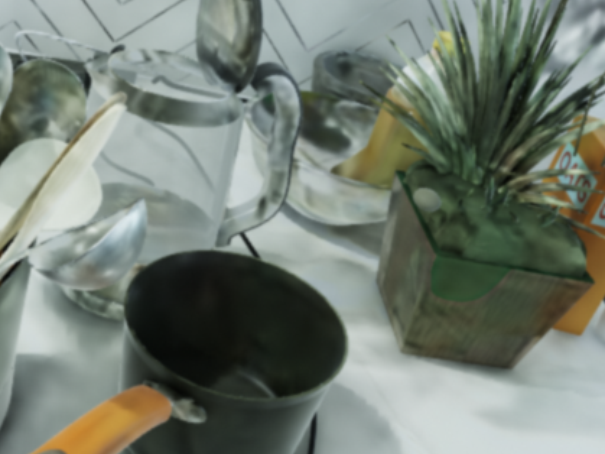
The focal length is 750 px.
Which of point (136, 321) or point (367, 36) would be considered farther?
point (367, 36)

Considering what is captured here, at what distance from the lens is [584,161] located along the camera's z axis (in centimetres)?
86.1

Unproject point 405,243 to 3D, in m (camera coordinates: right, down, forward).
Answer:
(0.105, 0.017, 0.772)

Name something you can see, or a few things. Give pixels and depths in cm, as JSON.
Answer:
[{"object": "potted plant", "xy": [468, 249], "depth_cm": 68.8}, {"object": "small pot", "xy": [205, 334], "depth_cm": 65.7}, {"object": "steel ladle", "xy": [119, 249], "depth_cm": 38.0}]

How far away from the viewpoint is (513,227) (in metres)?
0.706

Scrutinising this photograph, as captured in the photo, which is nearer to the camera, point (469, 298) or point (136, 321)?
point (136, 321)

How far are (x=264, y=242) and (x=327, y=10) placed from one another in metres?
0.489

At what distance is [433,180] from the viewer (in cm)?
76.2

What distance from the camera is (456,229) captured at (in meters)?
0.691

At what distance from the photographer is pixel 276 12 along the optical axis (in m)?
1.187

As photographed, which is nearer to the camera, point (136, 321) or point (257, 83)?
point (136, 321)

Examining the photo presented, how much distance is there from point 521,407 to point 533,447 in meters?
0.054

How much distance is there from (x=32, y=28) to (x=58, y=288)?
0.592m

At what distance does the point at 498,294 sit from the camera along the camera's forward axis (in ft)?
2.368

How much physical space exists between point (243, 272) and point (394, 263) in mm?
225

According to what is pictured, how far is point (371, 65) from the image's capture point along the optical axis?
123.4cm

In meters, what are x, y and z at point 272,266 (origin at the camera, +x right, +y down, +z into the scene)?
(-0.026, 0.033, 0.630)

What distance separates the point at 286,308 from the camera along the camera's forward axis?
2.081 ft
